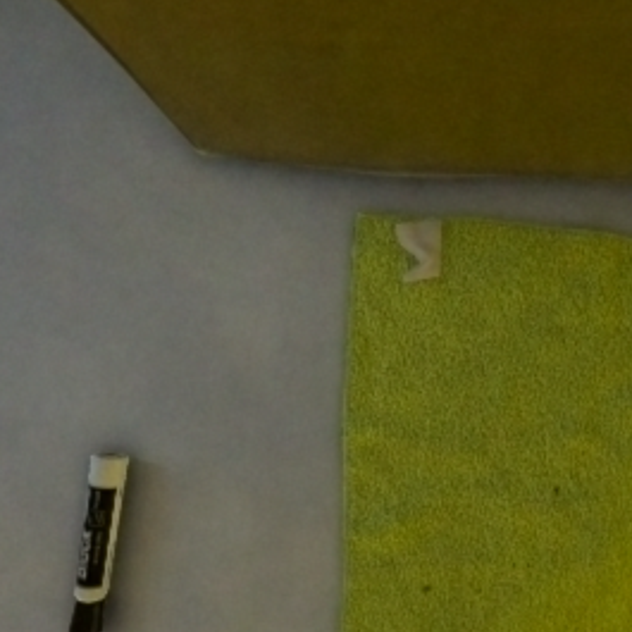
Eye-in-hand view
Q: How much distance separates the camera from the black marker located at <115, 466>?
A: roughly 300 mm
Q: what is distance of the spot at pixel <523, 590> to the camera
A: roughly 244 mm
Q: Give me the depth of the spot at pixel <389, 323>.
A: roughly 284 mm
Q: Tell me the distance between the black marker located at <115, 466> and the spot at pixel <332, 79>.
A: roughly 239 mm
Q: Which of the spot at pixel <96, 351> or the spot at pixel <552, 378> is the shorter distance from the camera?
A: the spot at pixel <552, 378>
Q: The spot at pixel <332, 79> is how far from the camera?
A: roughly 223 mm
